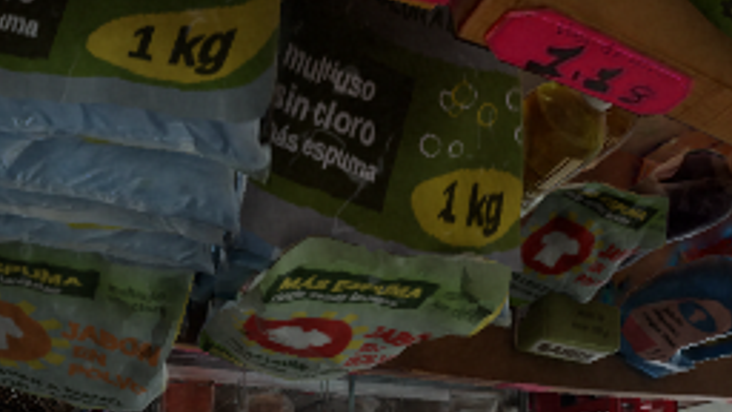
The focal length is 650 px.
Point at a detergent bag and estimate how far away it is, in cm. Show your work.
Position in the image: (327, 336)
Opposite edges: (240, 299), (482, 328)
Apparent size = sqrt((482 - 240)^2 + (328 - 299)^2) = 244 px
Real size: about 13.3 cm
Depth = focal length * real size / apparent size = 650 * 13.3 / 244 = 35.4 cm
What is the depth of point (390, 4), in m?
0.345
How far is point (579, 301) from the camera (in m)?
0.515
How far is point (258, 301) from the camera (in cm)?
32.2
